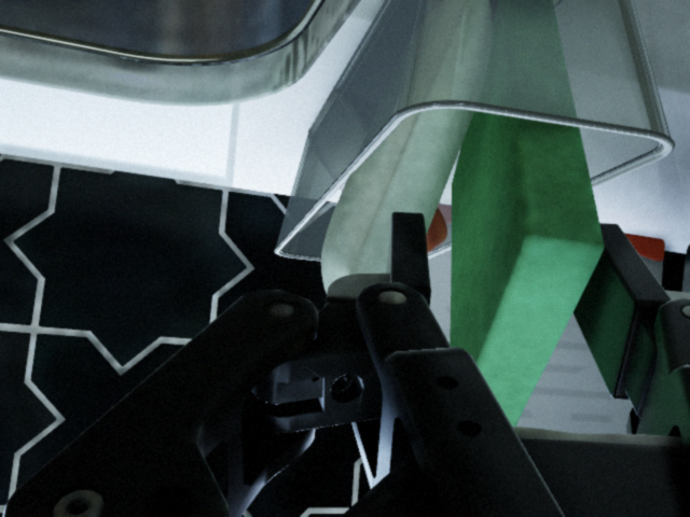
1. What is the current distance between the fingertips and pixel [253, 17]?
22.0cm
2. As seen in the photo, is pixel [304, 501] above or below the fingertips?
below
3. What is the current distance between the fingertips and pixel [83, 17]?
26.4cm
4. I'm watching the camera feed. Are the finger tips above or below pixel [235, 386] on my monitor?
above
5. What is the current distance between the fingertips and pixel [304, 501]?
36.2cm
